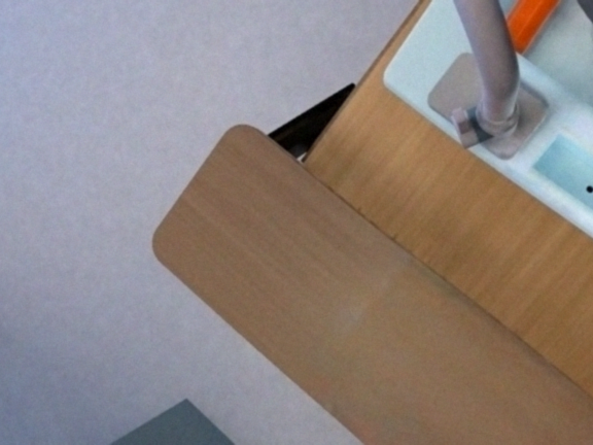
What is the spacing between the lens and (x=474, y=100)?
1.468 feet

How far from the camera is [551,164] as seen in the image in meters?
0.47

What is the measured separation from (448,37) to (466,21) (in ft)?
0.61

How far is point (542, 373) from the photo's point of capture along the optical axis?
16.92 inches

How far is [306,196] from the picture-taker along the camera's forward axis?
0.48m

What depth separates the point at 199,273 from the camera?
509 millimetres

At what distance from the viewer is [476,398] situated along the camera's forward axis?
44.3 centimetres

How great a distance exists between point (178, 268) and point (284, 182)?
0.12 m

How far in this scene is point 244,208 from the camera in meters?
0.50

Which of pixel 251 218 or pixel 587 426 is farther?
pixel 251 218

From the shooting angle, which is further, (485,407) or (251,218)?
(251,218)

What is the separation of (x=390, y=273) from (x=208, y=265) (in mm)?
150

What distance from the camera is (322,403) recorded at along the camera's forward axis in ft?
1.57

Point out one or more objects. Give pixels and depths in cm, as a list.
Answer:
- gray faucet [495,116]: 37.0 cm

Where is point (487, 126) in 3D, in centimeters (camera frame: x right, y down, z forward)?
(12.8, -6.4, 40.6)

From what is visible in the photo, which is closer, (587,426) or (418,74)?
(587,426)

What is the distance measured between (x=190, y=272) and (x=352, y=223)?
0.468ft

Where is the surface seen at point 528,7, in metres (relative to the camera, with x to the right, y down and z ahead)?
(0.181, -0.167, 0.471)
